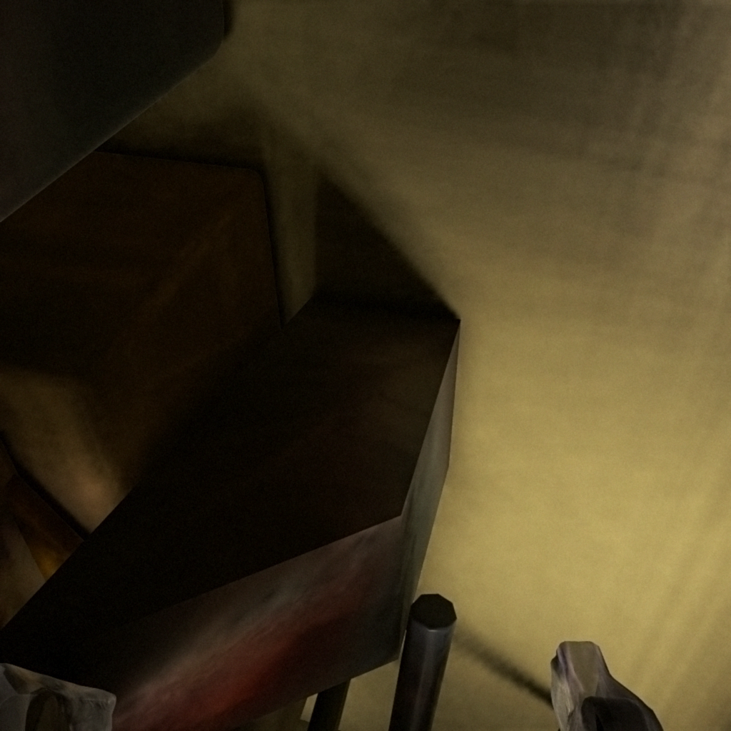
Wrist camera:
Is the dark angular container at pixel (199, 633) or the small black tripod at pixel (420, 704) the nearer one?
The dark angular container.
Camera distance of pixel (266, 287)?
204 mm.
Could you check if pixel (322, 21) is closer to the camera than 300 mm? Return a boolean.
True
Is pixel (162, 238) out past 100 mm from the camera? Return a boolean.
True
